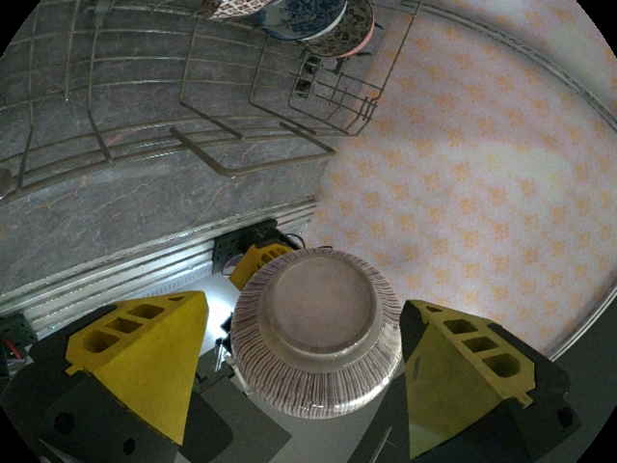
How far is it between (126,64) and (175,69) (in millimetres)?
66

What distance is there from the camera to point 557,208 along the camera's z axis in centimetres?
40.1

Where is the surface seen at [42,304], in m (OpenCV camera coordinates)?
(-0.402, 0.110, 0.197)

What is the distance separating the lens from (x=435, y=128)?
55.6 cm

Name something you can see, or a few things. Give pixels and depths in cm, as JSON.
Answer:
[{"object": "grey wire dish rack", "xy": [316, 63], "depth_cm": 35.1}, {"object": "striped bowl", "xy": [310, 322], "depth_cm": 10.1}]

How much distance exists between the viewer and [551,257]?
430 millimetres

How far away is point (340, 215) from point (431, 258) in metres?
0.318

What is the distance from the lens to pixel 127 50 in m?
0.156

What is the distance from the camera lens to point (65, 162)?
3.61 inches

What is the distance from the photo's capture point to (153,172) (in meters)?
0.285

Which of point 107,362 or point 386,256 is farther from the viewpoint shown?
point 386,256

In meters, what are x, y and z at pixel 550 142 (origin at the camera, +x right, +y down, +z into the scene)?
(0.625, -0.230, 0.373)

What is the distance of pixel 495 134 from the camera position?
467mm

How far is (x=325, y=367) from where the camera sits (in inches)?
3.77

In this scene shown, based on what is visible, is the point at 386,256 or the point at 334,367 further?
the point at 386,256

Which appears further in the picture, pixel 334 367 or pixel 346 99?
pixel 346 99

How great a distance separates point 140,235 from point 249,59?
31.7 cm

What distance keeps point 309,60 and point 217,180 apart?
27.6 centimetres
